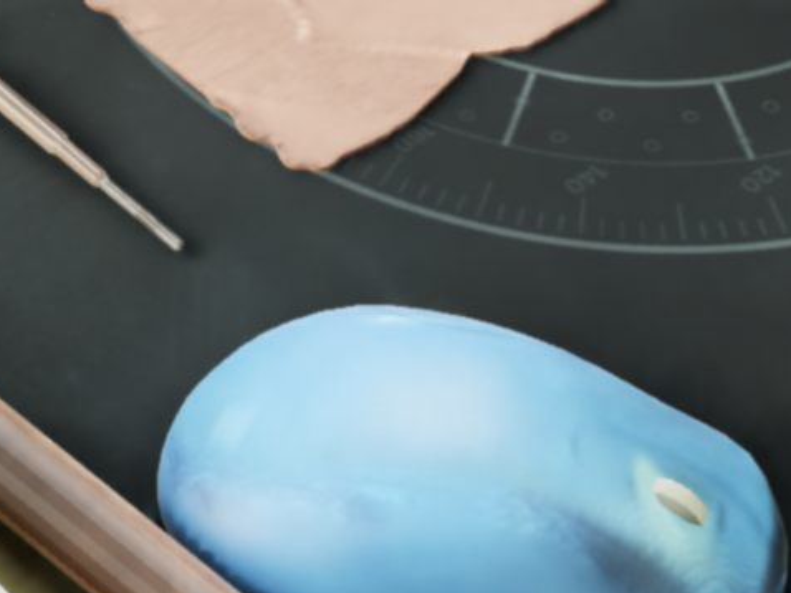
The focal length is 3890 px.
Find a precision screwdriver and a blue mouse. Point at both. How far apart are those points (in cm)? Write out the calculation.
Precision screwdriver: pixel (15, 108), depth ≈ 82.2 cm
Blue mouse: pixel (527, 515), depth ≈ 72.2 cm
Gap across the image ≈ 13.8 cm
Depth gap = 82.2 - 72.2 = 10.0 cm
Total distance = √(gap across the image² + depth gap²) = √(13.8² + 10.0²) = 17.0 cm
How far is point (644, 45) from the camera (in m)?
0.862
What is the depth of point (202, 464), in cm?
74.1
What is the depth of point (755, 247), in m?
0.822
